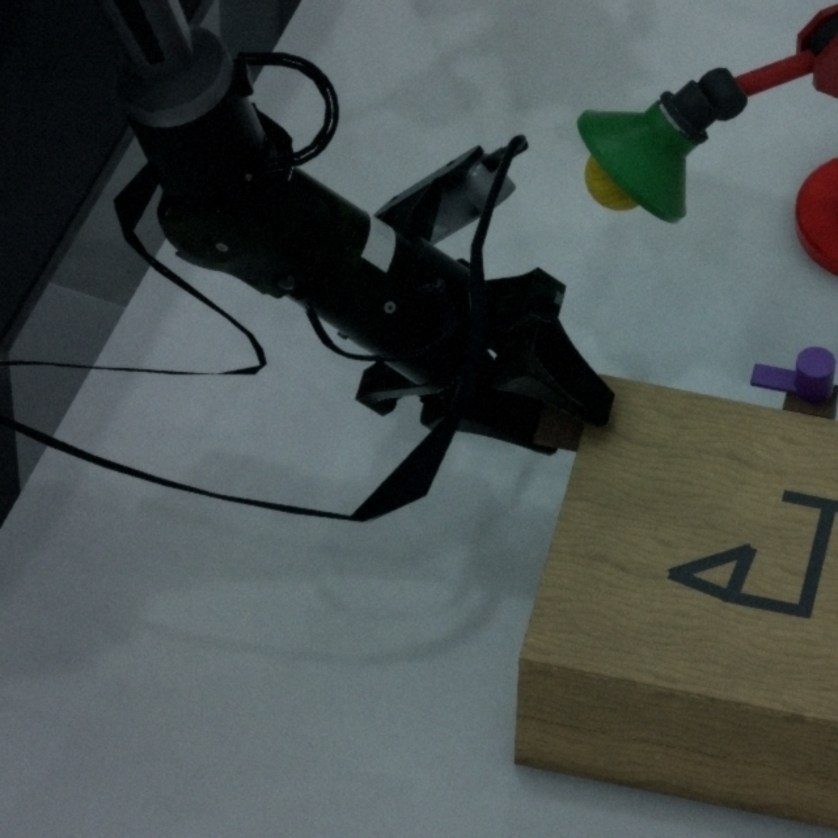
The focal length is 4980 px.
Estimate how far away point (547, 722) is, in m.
2.483
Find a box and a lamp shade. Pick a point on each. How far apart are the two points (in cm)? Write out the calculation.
Box: at (816, 684), depth ~ 244.4 cm
Lamp shade: at (629, 140), depth ~ 257.5 cm
Offset in the image plane ~ 28.9 cm
Depth offset = 257.5 - 244.4 = 13.1 cm
Distance = sqrt(offset in the image plane**2 + depth offset**2) = sqrt(28.9**2 + 13.1**2) = 31.7 cm
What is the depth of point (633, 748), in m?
2.485
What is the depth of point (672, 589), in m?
2.474
